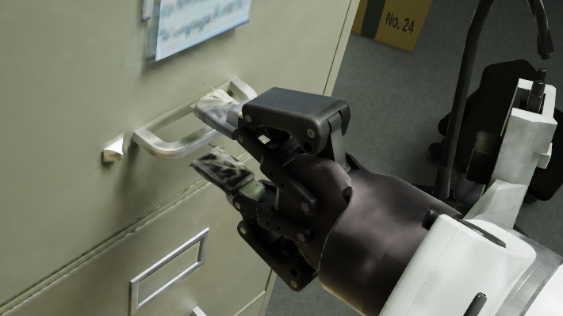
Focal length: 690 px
How far off is the surface at (128, 223) from whoever took this picture?
(a) 50.9 centimeters
(b) 30.9 centimeters
(c) 83.8 centimeters
(a) 50.9 centimeters
Need depth of the surface at (262, 300) from the camera.
(a) 42.7 centimeters
(b) 181.3 centimeters
(c) 88.0 centimeters
(c) 88.0 centimeters
Give me the range from the camera to the surface at (549, 175).
(a) 569.2 centimeters
(b) 197.2 centimeters
(c) 335.0 centimeters
(b) 197.2 centimeters
Tell me the distance from the camera to the surface at (526, 271).
(a) 18.1 centimeters
(b) 31.6 centimeters
(c) 10.3 centimeters
(b) 31.6 centimeters
Please report the distance between the lens and the surface at (120, 51).
(a) 24.9 centimeters
(b) 38.6 centimeters
(b) 38.6 centimeters
Which is further into the scene, the surface at (239, 194) or the surface at (342, 134)?
(a) the surface at (239, 194)
(b) the surface at (342, 134)
(a) the surface at (239, 194)
